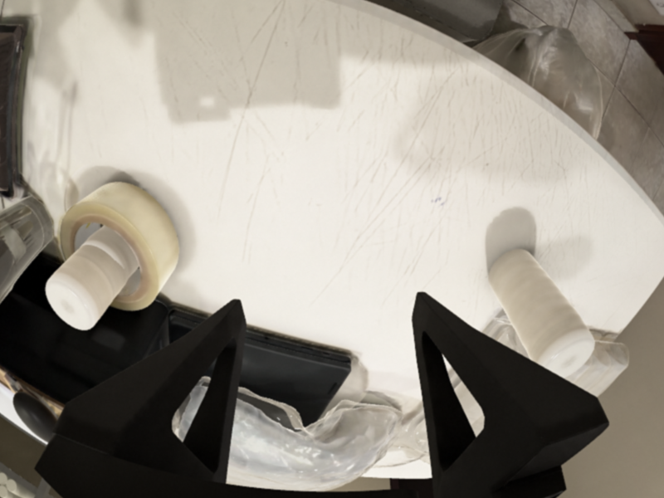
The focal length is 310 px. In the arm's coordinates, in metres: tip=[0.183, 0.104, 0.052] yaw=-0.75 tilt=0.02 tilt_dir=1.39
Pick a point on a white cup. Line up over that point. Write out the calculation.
White cup: at (107, 266)
Where the gripper would land: (331, 182)
Offset right in the image ≈ -0.177 m
Offset up in the image ≈ -0.035 m
Image right, in the arm's axes = (cos(yaw), sin(yaw)) = (cos(-0.75), sin(-0.75)) = (0.732, -0.682)
Image up, in the arm's axes = (-sin(yaw), cos(yaw)) = (0.682, 0.732)
Move = offset right · image right + offset up · image up = -0.177 · (0.732, -0.682) + (-0.035) · (0.682, 0.732) = (-0.153, 0.095) m
Target = tip + move = (0.183, 0.104) + (-0.153, 0.095) = (0.030, 0.199) m
Distance to move = √((-0.153)² + 0.095²) = 0.180 m
Already lined up (within 0.02 m)? 0.180 ≥ 0.02, so no
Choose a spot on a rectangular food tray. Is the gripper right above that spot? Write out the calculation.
Rectangular food tray: at (6, 193)
Where the gripper would land: (331, 182)
Offset right in the image ≈ -0.352 m
Offset up in the image ≈ 0.033 m (measured parallel to the ground, though from here the point appears below the landing spot)
Image right, in the arm's axes = (cos(yaw), sin(yaw)) = (cos(-0.75), sin(-0.75)) = (0.732, -0.682)
Image up, in the arm's axes = (-sin(yaw), cos(yaw)) = (0.682, 0.732)
Move = offset right · image right + offset up · image up = -0.352 · (0.732, -0.682) + 0.033 · (0.682, 0.732) = (-0.235, 0.264) m
Target = tip + move = (0.183, 0.104) + (-0.235, 0.264) = (-0.052, 0.368) m
Distance to move = √((-0.235)² + 0.264²) = 0.353 m
Lined up (within 0.02 m)? 0.353 ≥ 0.02, so no
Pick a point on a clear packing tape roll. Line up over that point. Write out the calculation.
Clear packing tape roll: at (151, 276)
Where the gripper would land: (331, 182)
Offset right in the image ≈ -0.150 m
Offset up in the image ≈ -0.058 m
Image right, in the arm's axes = (cos(yaw), sin(yaw)) = (cos(-0.75), sin(-0.75)) = (0.732, -0.682)
Image up, in the arm's axes = (-sin(yaw), cos(yaw)) = (0.682, 0.732)
Move = offset right · image right + offset up · image up = -0.150 · (0.732, -0.682) + (-0.058) · (0.682, 0.732) = (-0.149, 0.060) m
Target = tip + move = (0.183, 0.104) + (-0.149, 0.060) = (0.034, 0.164) m
Distance to move = √((-0.149)² + 0.060²) = 0.161 m
Already lined up (within 0.02 m)? 0.161 ≥ 0.02, so no
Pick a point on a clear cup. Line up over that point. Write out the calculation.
Clear cup: at (29, 231)
Where the gripper would land: (331, 182)
Offset right in the image ≈ -0.307 m
Offset up in the image ≈ -0.009 m
Image right, in the arm's axes = (cos(yaw), sin(yaw)) = (cos(-0.75), sin(-0.75)) = (0.732, -0.682)
Image up, in the arm's axes = (-sin(yaw), cos(yaw)) = (0.682, 0.732)
Move = offset right · image right + offset up · image up = -0.307 · (0.732, -0.682) + (-0.009) · (0.682, 0.732) = (-0.231, 0.203) m
Target = tip + move = (0.183, 0.104) + (-0.231, 0.203) = (-0.048, 0.307) m
Distance to move = √((-0.231)² + 0.203²) = 0.308 m
Already lined up (within 0.02 m)? 0.308 ≥ 0.02, so no
